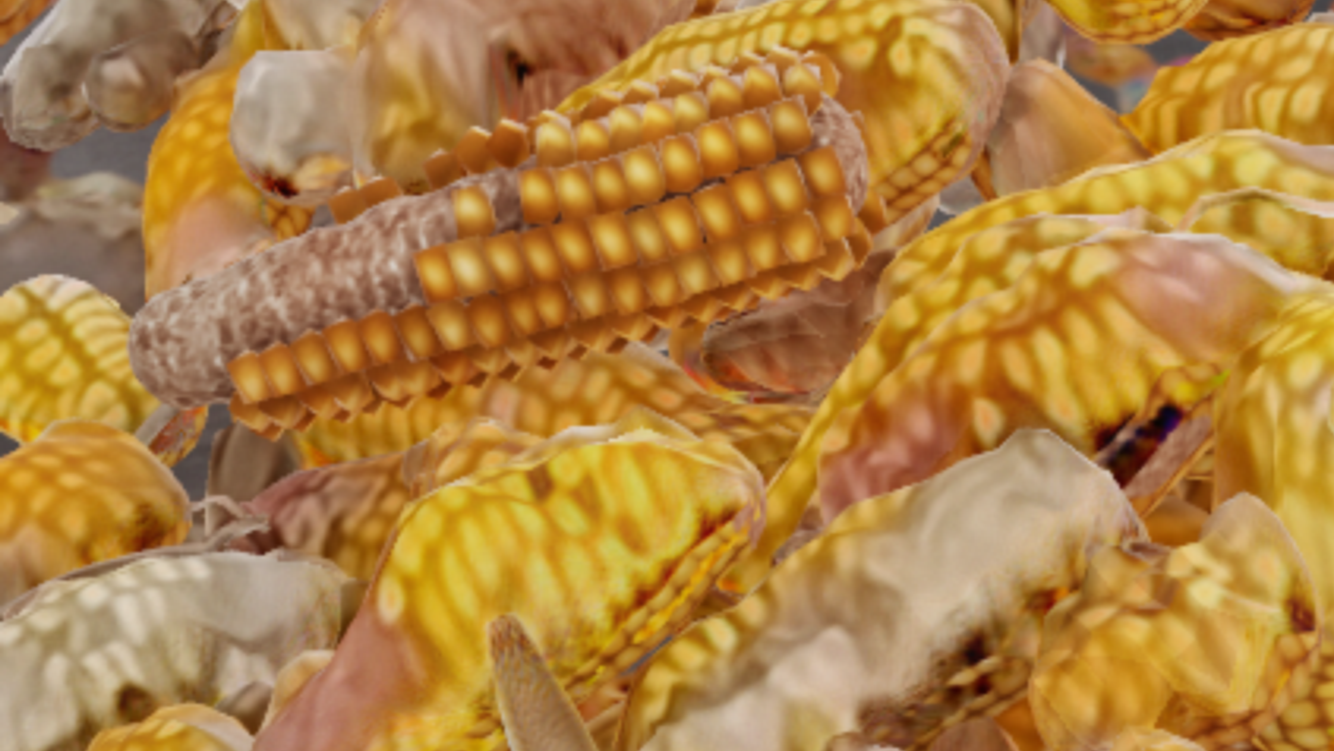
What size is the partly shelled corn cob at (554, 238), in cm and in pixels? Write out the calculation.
Actual size ≈ 11.8 cm
Edge pixels: (129, 363), (872, 145)
Size in pixels = √((872 - 129)² + (363 - 145)²) = 774 px
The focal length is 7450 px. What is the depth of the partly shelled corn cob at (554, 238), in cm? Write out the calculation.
Distance = focal length · actual size / size in pixels = 7450 · 11.8 / 774 = 113.6 cm
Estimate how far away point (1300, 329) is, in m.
1.04
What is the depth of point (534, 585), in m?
1.04
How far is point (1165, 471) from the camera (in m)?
1.05
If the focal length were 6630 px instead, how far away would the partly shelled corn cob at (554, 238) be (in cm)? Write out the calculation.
Distance = focal length · actual size / size in pixels = 6630 · 11.8 / 774 = 101.1 cm
